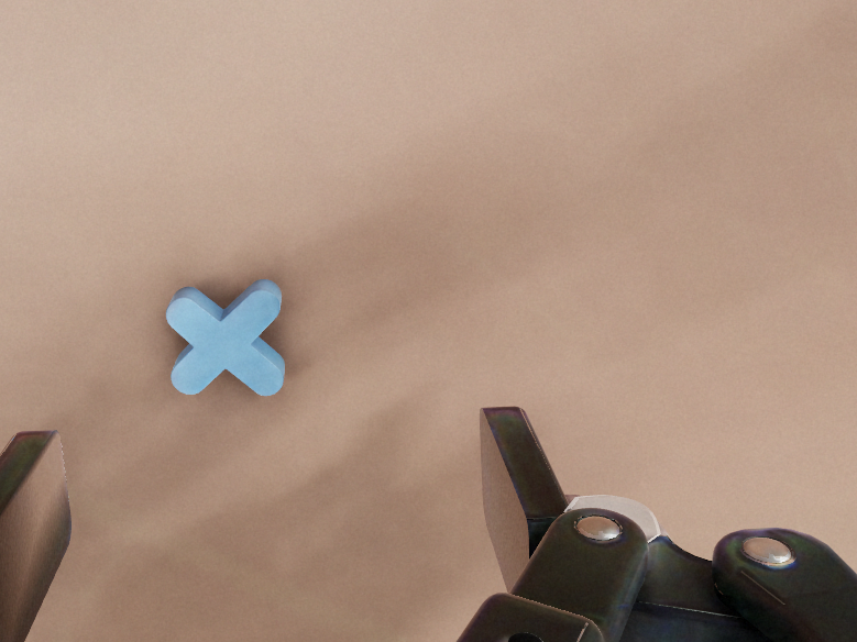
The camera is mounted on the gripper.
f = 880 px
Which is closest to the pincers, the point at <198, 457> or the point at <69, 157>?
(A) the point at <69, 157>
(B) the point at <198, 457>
(B)
